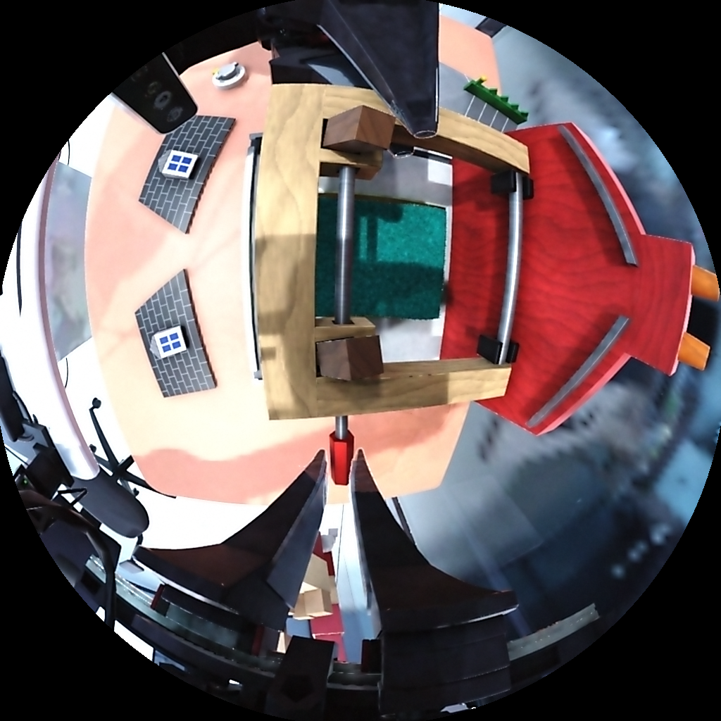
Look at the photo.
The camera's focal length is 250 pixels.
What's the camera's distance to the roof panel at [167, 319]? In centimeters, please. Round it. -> The camera is 18 centimetres from the roof panel at [167, 319].
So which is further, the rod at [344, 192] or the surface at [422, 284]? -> The farther one is the surface at [422, 284].
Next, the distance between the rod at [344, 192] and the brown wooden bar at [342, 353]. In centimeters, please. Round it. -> Around 5 centimetres.
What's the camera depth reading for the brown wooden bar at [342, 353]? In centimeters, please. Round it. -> About 6 centimetres.
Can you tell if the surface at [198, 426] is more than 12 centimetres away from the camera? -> yes
